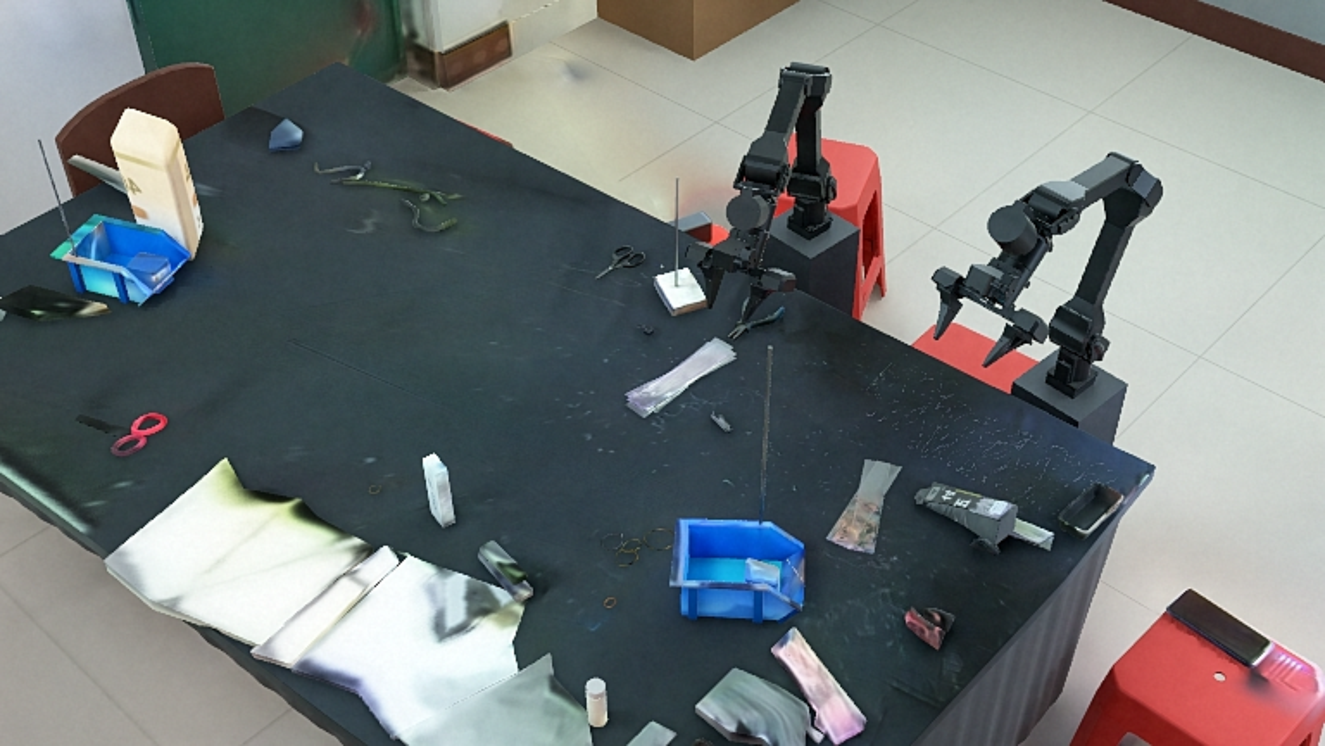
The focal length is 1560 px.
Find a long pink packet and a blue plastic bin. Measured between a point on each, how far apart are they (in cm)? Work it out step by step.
Long pink packet: pixel (828, 701), depth ≈ 218.9 cm
Blue plastic bin: pixel (699, 567), depth ≈ 237.5 cm
Offset across the image ≈ 24.3 cm
Depth offset = 237.5 - 218.9 = 18.6 cm
Total distance = sqrt(offset across the image^2 + depth offset^2) = sqrt(24.3^2 + 18.6^2) = 30.6 cm
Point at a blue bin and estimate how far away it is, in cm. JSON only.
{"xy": [109, 251], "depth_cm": 298.9}
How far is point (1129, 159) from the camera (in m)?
2.396
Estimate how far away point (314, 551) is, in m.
2.402
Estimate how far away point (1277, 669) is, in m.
2.603
